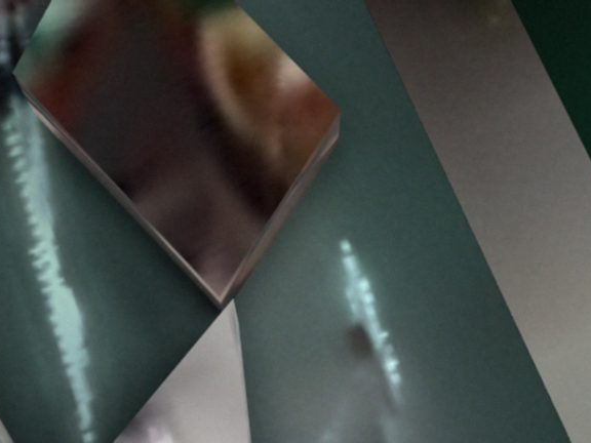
The picture puts the small flat rectangular block at pixel (200, 188) at a depth of 386 mm.
The picture puts pixel (206, 56) at a depth of 393 mm.
The picture puts pixel (208, 160) at a depth of 388 mm.
The picture puts pixel (183, 416) at a depth of 362 mm.
The picture puts pixel (221, 248) at a depth of 384 mm.
